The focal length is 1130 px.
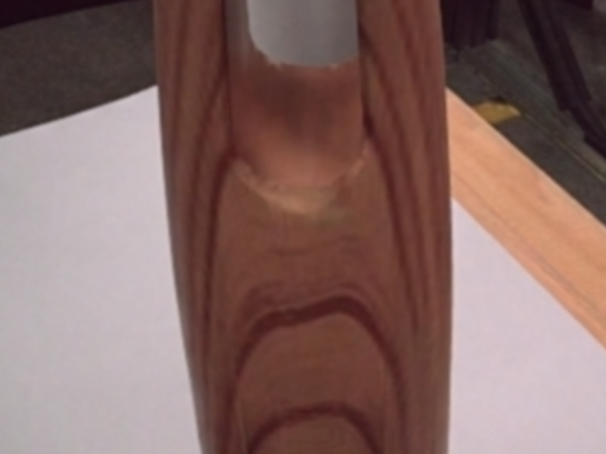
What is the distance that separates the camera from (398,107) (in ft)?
0.25

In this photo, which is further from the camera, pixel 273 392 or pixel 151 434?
pixel 151 434

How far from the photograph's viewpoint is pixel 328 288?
0.09m

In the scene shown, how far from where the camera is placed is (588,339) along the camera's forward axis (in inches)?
22.97

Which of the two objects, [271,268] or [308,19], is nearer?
[271,268]

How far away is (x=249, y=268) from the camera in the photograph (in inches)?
3.36

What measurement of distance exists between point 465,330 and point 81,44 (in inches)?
56.26

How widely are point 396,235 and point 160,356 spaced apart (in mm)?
514

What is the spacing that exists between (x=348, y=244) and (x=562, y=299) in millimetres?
571

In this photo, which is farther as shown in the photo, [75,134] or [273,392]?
[75,134]

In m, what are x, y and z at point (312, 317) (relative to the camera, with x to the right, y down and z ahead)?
(0.001, 0.007, 0.087)

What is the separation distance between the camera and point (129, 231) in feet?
2.16

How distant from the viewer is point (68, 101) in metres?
1.78

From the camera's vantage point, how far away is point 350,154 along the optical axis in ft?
0.26

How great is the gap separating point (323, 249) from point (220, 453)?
0.097 feet

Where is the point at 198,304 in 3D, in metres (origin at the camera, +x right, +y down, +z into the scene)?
(-0.008, 0.006, 0.091)

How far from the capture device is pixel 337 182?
0.08m

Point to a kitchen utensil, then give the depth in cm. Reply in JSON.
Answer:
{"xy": [345, 233], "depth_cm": 8.2}
